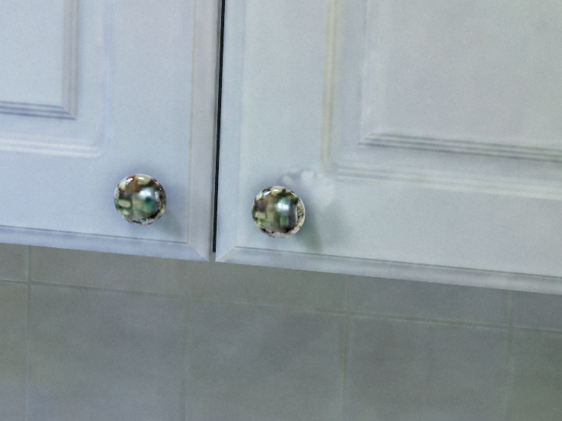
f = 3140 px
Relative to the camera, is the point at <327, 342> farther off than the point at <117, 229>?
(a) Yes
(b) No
(a)
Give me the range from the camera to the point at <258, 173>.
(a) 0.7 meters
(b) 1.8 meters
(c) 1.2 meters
(b)
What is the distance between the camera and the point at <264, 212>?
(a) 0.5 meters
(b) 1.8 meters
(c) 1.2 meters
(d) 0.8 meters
(b)
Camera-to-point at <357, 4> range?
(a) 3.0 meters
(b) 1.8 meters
(b)
